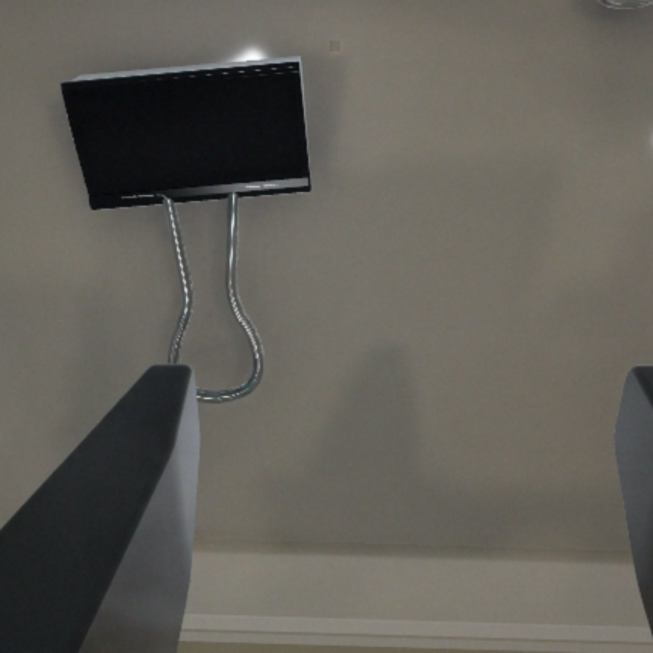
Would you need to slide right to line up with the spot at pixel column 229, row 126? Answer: no
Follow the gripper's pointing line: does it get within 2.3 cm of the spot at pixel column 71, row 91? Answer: no
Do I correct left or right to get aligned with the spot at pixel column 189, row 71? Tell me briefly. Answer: Left, judging by the image.
